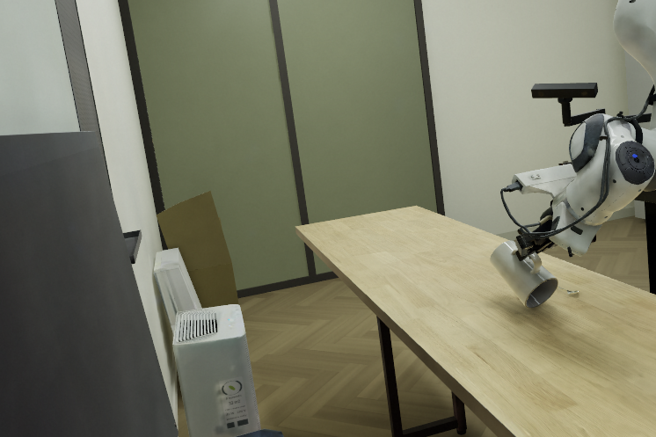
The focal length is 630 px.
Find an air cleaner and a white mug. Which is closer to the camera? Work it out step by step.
Air cleaner: at (213, 357), depth ~ 189.6 cm
White mug: at (521, 273), depth ~ 127.0 cm
Comparison: 127.0 < 189.6
Closer to the camera: white mug
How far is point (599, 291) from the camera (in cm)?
134.8
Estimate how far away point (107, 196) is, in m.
1.127
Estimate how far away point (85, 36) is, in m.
1.675
